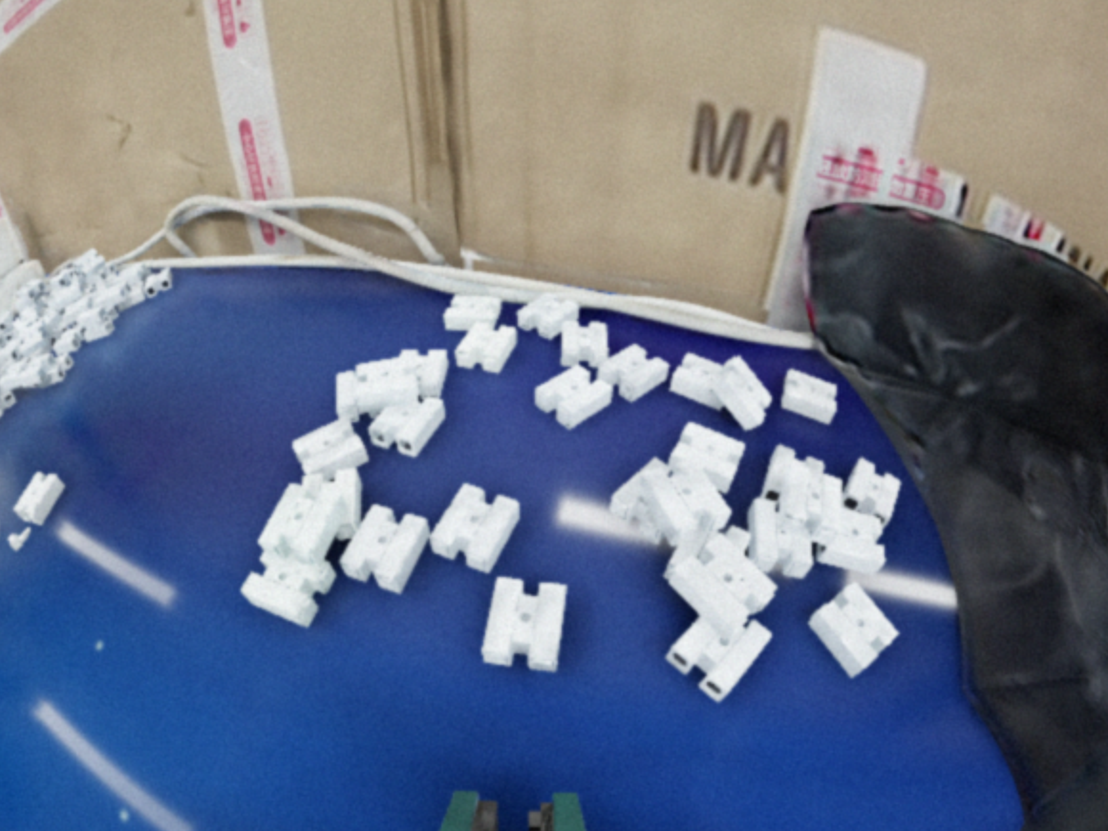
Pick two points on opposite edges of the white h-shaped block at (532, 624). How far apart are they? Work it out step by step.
Actual size ≈ 1.7 cm
Opposite edges: (489, 619), (561, 628)
Apparent size = √((561 − 489)² + (628 − 619)²) = 73 px
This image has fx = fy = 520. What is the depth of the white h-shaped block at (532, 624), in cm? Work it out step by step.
Distance from the camera = focal length × actual size ÷ apparent size = 520 × 1.7 ÷ 73 = 12.1 cm
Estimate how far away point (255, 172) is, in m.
0.244
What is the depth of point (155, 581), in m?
0.131
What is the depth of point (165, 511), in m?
0.149
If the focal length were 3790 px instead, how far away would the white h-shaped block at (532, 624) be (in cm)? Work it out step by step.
Distance from the camera = focal length × actual size ÷ apparent size = 3790 × 1.7 ÷ 73 = 88.3 cm
